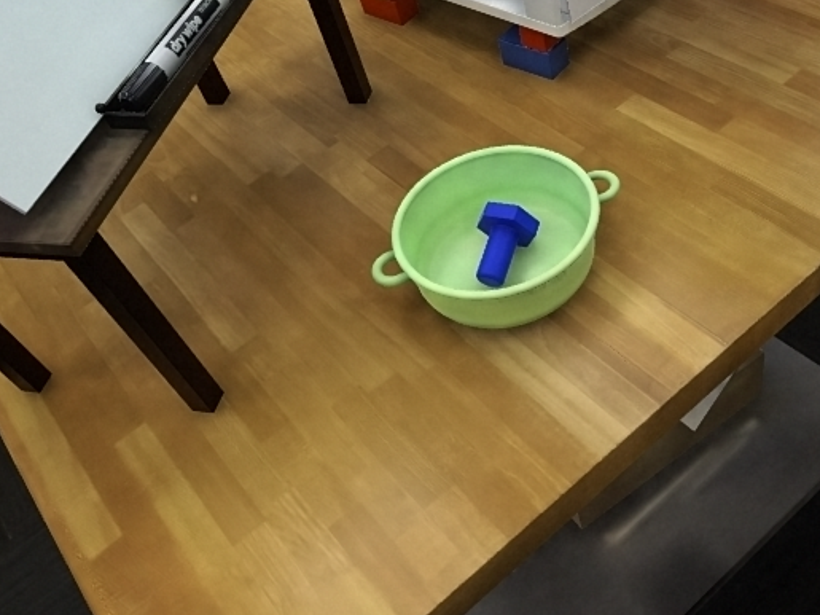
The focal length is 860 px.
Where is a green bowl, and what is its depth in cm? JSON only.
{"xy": [448, 263], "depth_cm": 69.2}
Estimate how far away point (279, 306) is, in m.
0.703
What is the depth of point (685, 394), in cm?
59.0
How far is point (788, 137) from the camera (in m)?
0.705
